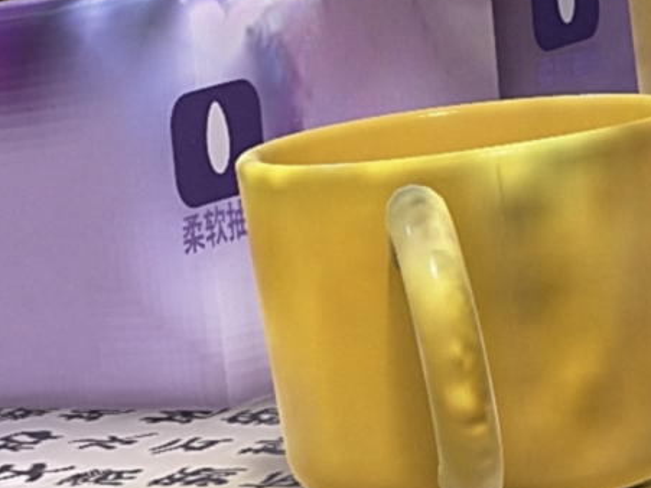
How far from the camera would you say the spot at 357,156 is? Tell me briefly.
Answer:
1126 mm from the camera.
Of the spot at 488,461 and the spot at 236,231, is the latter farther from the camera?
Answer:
yes
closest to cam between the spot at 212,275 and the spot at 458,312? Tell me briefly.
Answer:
The spot at 458,312 is in front.
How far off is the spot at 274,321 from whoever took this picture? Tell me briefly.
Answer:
It's about 1080 mm away.
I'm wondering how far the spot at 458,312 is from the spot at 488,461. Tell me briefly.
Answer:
Approximately 34 mm.
